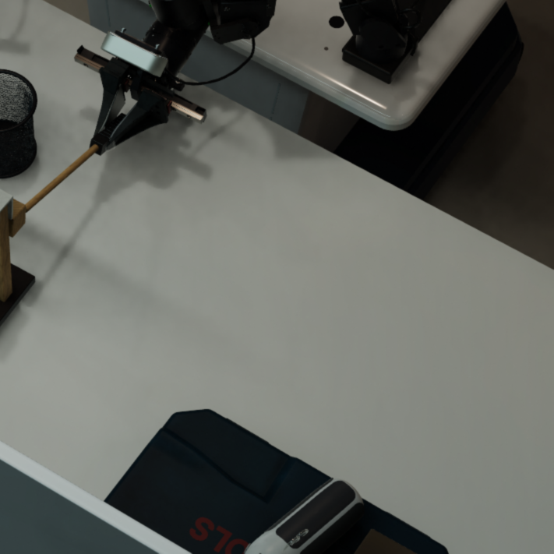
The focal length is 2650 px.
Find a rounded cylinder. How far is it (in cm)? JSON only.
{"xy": [333, 509], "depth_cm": 268.9}
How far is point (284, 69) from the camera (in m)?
3.201
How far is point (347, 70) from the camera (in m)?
3.184
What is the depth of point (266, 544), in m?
2.662
